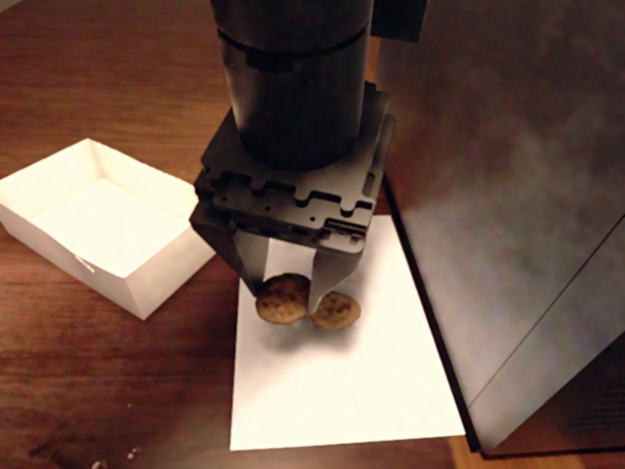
* **the spot at (111, 53) vs the round cookie at pixel (284, 287) farther:** spot at (111, 53)
* **Distance (the round cookie at pixel (284, 287), the spot at (104, 61)) (centimeters):** 59.5
* **estimated depth of the white box at pixel (57, 222) (centimeters):** 36.8
* **the spot at (593, 169) vs the spot at (104, 61) farther:** spot at (104, 61)
* **depth order the spot at (518, 2) vs the spot at (384, 336) - farther:** spot at (384, 336)
* **depth reading for the spot at (183, 7) (centimeters):** 87.4
